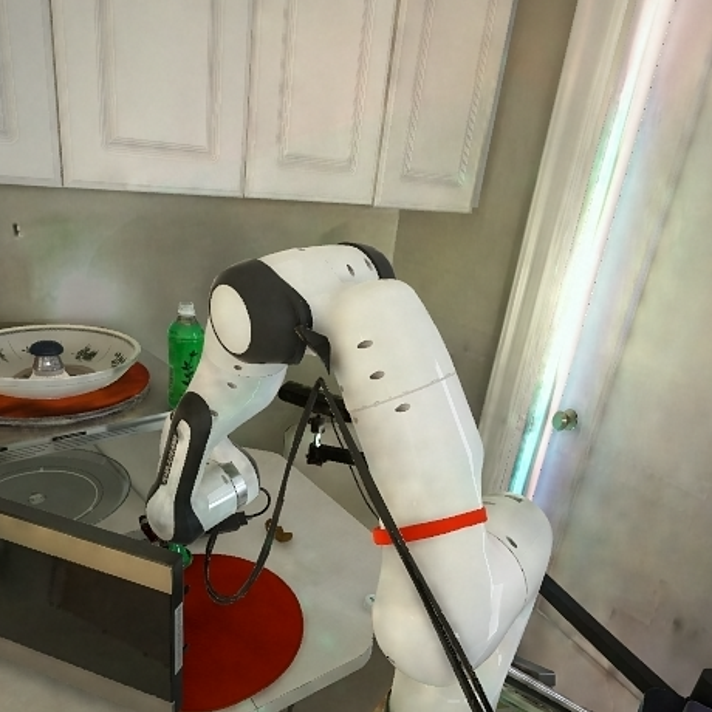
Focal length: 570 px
- line length the round disc at (11, 421) to the cabinet door at (316, 85): 0.87 m
- camera depth of the point at (605, 562): 1.56 m
- distance from the point at (452, 297) to the microwave at (92, 599): 1.30 m
- viewer distance to the point at (601, 474): 1.57 m
- distance camera to the cabinet door at (316, 85): 1.21 m
